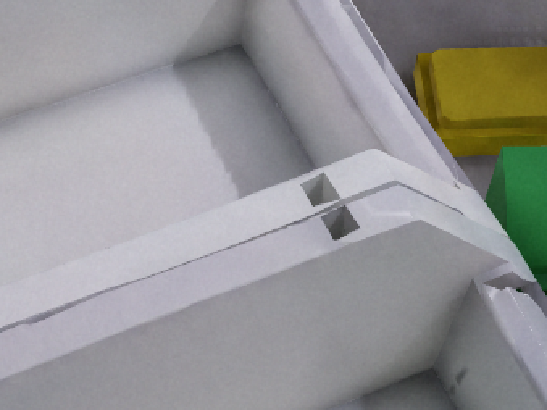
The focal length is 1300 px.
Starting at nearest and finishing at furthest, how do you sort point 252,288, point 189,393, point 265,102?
point 252,288 < point 189,393 < point 265,102

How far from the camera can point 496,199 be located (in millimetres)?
354

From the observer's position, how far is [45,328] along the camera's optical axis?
256 millimetres

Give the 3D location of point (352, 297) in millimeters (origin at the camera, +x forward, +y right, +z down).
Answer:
(289, 18, 21)

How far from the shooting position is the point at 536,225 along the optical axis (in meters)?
0.34

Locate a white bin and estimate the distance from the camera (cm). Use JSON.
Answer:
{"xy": [86, 46], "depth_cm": 37.3}

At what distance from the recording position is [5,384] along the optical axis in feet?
0.83

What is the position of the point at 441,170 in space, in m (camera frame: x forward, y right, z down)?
(0.333, 0.043, -0.009)

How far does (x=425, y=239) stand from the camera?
28.3 centimetres

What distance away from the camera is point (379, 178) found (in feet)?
0.92

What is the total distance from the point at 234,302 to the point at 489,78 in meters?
0.15

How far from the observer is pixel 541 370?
0.969 ft

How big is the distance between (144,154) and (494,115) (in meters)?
0.10

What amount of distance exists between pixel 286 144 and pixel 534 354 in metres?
0.11

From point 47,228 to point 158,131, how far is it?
0.04 meters

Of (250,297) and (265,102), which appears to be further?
(265,102)

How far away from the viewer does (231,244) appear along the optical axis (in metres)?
0.27

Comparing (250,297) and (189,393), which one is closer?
(250,297)
